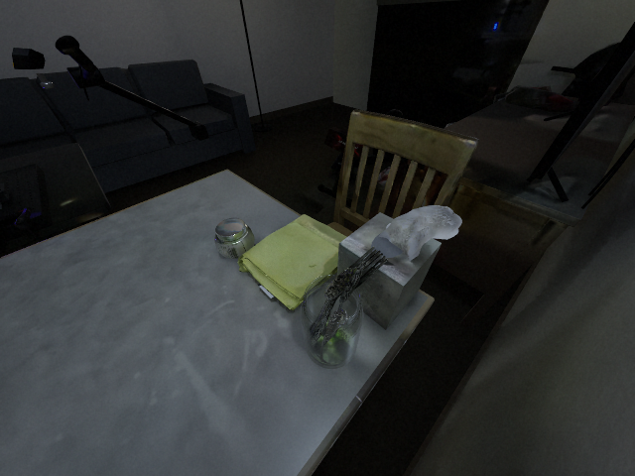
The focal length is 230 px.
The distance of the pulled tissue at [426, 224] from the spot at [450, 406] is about 90.7 cm.
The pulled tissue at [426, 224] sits 30.3 cm from the camera.
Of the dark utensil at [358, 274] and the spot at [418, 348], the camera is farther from the spot at [418, 348].
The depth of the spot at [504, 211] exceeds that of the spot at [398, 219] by 46.1 cm.
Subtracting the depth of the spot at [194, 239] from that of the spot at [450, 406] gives 29.1 cm.
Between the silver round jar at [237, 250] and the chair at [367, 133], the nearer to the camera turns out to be the silver round jar.
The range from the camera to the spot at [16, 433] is 29.9 cm.
